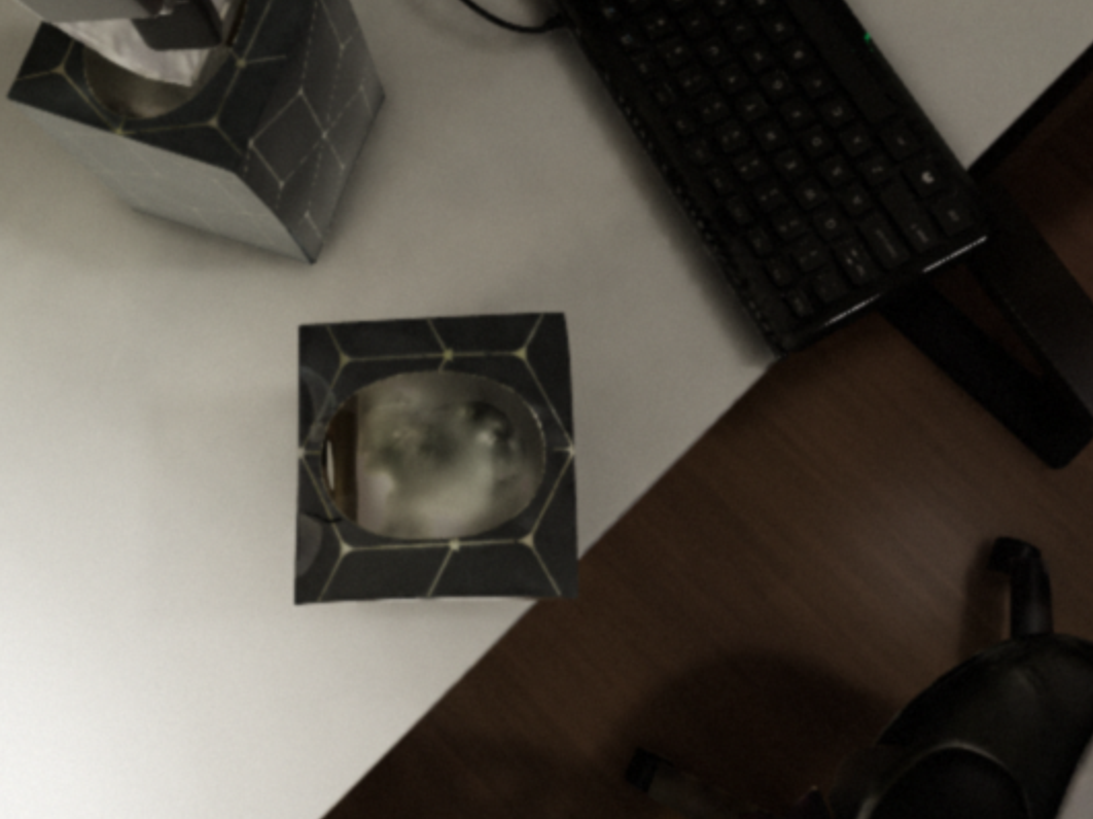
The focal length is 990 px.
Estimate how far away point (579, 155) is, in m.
0.548
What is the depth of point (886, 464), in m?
1.237
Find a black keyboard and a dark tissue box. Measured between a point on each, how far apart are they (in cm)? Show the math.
Black keyboard: at (704, 27), depth ~ 53.2 cm
Dark tissue box: at (492, 482), depth ~ 41.2 cm
Offset in the image plane ~ 26.3 cm
Depth offset = 53.2 - 41.2 = 12.0 cm
Straight-line distance = sqrt(offset in the image plane**2 + depth offset**2) = sqrt(26.3**2 + 12.0**2) = 28.9 cm
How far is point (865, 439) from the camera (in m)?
1.244
